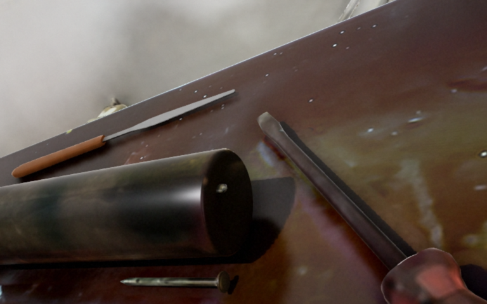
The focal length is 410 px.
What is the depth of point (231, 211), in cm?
11.2
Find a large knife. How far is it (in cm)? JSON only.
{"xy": [184, 196], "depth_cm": 10.3}
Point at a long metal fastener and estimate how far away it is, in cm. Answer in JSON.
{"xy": [219, 282], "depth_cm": 10.7}
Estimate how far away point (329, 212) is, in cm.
11.6
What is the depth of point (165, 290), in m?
0.12
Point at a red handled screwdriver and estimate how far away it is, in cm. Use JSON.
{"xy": [447, 287], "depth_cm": 7.3}
